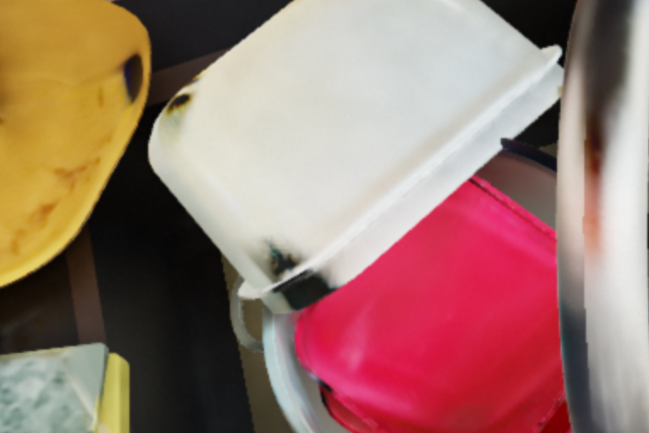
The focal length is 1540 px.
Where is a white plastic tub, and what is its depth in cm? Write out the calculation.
Pixel: (438, 70)
Edges: (208, 235), (480, 1)
Size in the image = sqrt((480 - 208)**2 + (235 - 1)**2) = 359 px
Real size ~ 20.5 cm
Depth = focal length * real size / size in the image = 1540 * 20.5 / 359 = 87.9 cm
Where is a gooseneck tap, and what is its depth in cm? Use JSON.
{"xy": [607, 104], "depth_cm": 44.4}
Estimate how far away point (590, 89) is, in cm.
44.7
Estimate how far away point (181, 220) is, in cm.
106.4
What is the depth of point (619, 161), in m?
0.44
